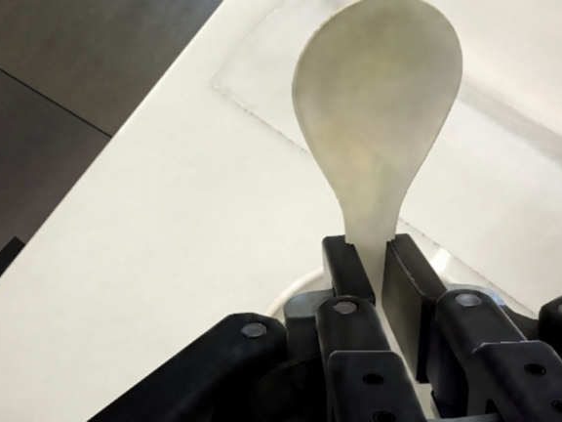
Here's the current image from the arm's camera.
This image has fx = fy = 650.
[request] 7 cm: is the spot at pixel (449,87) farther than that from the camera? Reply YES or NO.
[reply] YES
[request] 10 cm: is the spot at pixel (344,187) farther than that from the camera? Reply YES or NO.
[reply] YES
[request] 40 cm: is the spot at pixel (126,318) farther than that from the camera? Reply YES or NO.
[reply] NO
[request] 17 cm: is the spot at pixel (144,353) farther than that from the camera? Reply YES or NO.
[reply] YES
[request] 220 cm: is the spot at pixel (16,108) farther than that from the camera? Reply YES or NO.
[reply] NO
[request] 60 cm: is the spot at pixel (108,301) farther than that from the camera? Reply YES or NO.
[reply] NO
